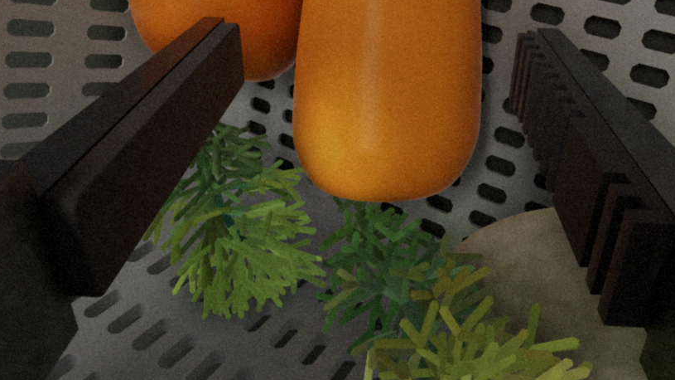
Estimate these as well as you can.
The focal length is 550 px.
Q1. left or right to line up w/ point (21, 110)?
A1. Left

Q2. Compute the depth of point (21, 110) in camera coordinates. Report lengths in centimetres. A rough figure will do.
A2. About 12 cm

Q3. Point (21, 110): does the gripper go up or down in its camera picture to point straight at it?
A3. Down

